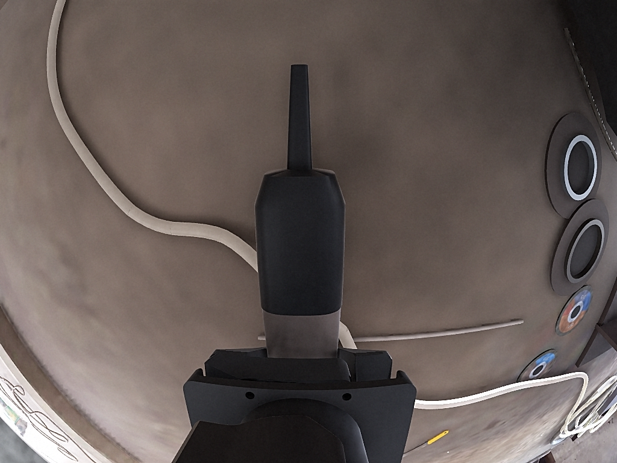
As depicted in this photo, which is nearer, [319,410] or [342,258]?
[319,410]

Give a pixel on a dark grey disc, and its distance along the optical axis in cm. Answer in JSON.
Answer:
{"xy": [580, 264], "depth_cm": 18.0}

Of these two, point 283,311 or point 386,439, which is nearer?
point 386,439

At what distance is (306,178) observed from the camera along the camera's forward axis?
123 millimetres

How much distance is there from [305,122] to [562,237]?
0.241 meters

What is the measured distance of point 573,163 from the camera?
150 mm

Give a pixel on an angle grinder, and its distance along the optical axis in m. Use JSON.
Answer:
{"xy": [300, 311], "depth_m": 0.144}

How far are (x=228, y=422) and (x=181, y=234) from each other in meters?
0.125

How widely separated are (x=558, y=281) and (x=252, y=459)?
0.294 m

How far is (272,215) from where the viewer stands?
4.97 inches

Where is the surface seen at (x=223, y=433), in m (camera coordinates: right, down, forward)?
(-0.029, 0.068, 0.070)

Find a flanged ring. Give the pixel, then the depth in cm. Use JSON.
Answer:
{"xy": [566, 164], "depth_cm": 14.5}

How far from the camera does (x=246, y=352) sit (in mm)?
128

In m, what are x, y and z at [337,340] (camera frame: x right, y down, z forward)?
(0.018, 0.069, 0.161)

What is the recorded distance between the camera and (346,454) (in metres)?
0.067

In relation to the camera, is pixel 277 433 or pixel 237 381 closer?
pixel 277 433

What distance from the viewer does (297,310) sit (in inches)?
5.65

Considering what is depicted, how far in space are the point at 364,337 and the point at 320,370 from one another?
0.104m

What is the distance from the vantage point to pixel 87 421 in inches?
12.63

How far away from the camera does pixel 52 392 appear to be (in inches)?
11.04
